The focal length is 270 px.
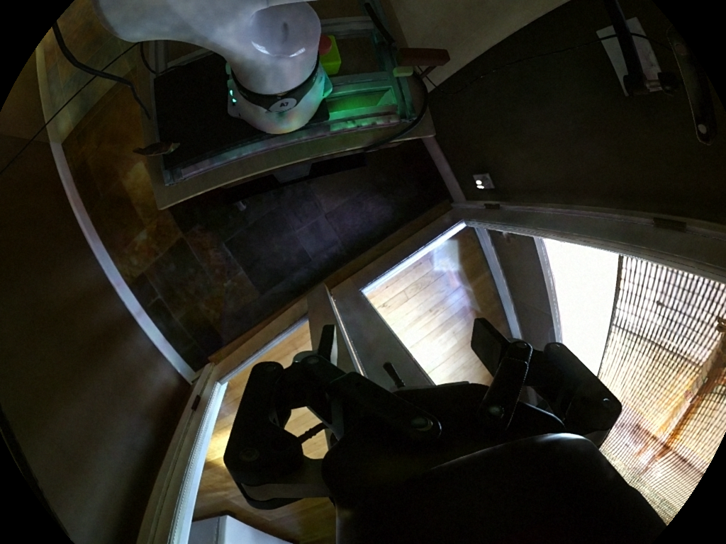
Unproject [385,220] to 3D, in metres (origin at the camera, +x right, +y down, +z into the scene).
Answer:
(0.108, -0.249, 1.308)

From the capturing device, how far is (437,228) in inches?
47.20

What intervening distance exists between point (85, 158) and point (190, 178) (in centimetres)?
131.7

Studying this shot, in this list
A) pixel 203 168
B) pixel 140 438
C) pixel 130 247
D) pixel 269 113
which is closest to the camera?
pixel 269 113

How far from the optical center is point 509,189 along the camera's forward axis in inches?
36.80

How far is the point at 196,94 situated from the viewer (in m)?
0.351

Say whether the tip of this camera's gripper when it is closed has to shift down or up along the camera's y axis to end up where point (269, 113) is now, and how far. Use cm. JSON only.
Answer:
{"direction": "up", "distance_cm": 26.5}

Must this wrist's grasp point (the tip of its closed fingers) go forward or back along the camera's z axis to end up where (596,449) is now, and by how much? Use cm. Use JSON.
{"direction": "back", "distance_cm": 14.0}

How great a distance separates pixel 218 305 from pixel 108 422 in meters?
0.775

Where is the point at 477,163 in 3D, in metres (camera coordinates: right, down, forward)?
(0.481, -0.455, 1.019)

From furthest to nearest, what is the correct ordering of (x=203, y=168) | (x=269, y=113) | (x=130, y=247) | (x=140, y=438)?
(x=130, y=247)
(x=140, y=438)
(x=203, y=168)
(x=269, y=113)

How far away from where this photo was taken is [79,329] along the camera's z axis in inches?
25.06

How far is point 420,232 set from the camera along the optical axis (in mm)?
1272

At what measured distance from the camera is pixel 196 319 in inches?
47.14

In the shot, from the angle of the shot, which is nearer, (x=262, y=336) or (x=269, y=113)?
(x=269, y=113)

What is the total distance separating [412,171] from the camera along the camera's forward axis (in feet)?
4.209

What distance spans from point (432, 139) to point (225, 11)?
1.241m

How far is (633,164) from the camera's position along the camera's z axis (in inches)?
15.51

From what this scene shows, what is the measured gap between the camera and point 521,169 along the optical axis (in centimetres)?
80.8

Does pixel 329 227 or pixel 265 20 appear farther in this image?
pixel 329 227

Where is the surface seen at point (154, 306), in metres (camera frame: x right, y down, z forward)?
(-1.085, 0.179, 1.125)

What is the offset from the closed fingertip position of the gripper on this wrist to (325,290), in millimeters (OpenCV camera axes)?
(-183, 40, 964)

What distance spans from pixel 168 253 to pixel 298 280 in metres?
0.678

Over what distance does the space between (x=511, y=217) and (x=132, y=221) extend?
169.3cm

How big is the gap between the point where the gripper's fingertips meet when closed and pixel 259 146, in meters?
0.414

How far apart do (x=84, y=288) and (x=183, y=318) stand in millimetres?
550

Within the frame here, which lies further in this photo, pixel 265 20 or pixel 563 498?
pixel 265 20
